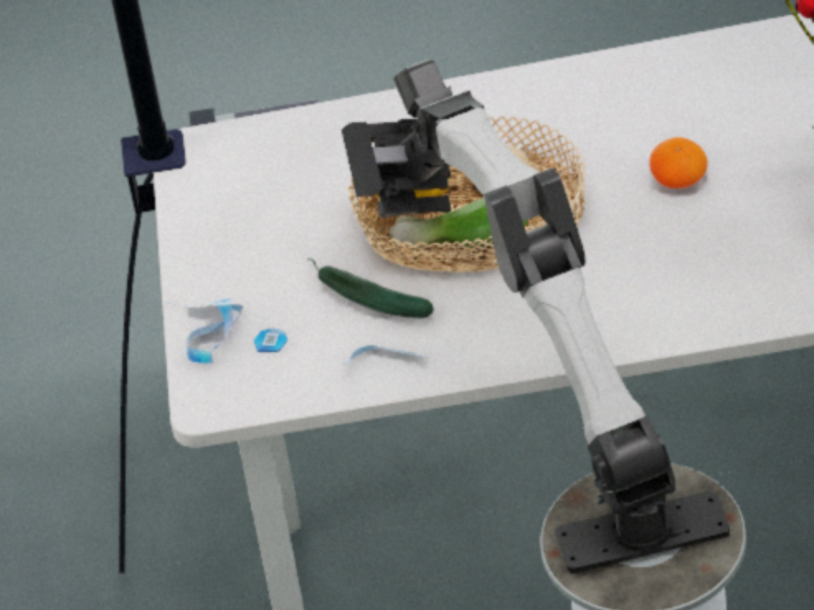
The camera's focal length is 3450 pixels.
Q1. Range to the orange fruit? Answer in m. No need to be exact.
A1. 4.5 m.

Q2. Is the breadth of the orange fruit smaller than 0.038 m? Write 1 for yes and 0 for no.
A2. 0

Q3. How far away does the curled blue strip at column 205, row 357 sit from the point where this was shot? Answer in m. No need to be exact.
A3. 4.4 m.

